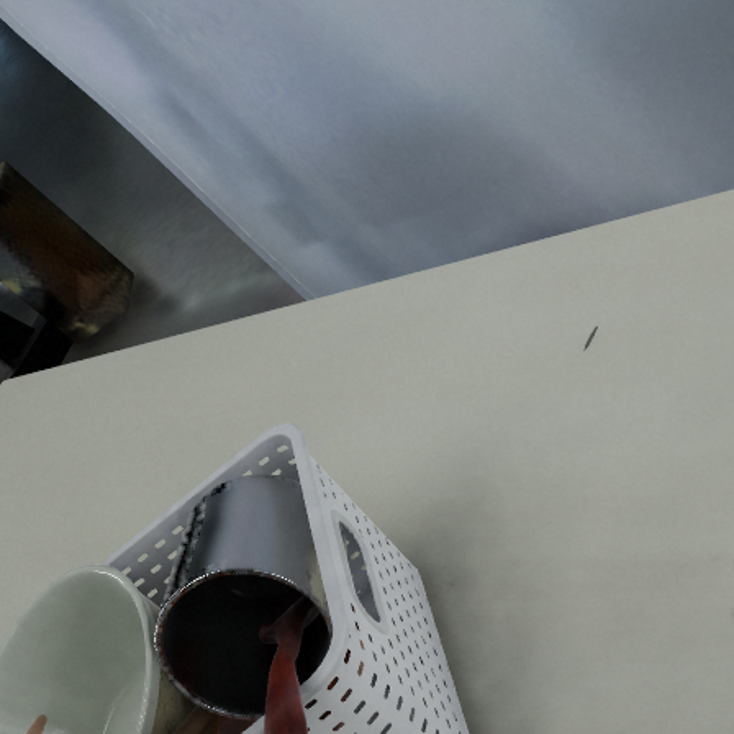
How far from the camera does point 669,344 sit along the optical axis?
0.619 metres

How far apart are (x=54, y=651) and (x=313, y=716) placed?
181 mm

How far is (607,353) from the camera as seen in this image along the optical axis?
64.4 cm

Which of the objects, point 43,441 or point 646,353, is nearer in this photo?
point 646,353

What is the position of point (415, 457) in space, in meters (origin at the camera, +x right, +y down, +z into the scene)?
(0.022, 0.042, 0.691)

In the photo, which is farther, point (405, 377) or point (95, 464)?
point (95, 464)

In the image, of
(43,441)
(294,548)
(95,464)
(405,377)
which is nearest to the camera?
(294,548)

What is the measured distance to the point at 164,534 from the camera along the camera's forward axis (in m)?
0.623

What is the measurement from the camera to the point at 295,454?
22.84 inches

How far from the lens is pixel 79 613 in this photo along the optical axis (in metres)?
0.628

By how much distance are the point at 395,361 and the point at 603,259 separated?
12.5 centimetres

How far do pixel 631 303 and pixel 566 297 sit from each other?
0.044m

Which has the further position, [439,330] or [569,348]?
[439,330]

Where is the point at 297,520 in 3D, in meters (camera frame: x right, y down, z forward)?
(-0.027, 0.059, 0.574)

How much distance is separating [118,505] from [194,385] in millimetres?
84

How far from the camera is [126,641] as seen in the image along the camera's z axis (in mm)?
635

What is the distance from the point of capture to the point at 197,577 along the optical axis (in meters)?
0.538

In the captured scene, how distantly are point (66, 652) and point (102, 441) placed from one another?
299 mm

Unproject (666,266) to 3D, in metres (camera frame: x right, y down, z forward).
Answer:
(0.131, -0.044, 0.655)

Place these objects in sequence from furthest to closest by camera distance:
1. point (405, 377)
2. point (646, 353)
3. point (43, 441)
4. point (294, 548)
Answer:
1. point (43, 441)
2. point (405, 377)
3. point (646, 353)
4. point (294, 548)

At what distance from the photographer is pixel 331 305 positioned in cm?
83.7

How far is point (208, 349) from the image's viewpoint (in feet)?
2.972

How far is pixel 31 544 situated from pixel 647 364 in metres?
0.436
